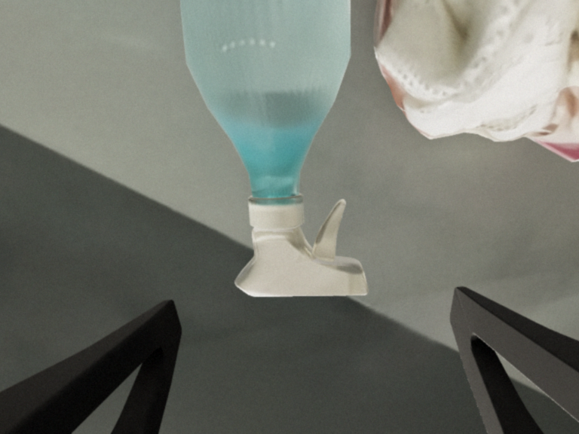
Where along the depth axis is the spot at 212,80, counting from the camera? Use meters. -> About 0.192 meters
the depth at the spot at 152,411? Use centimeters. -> About 9.9 centimeters
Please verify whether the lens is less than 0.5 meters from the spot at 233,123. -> Yes
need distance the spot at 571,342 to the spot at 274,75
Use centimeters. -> About 16.1 centimeters
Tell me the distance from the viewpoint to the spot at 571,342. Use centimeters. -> About 7.1 centimeters
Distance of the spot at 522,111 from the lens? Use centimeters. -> About 24.8 centimeters
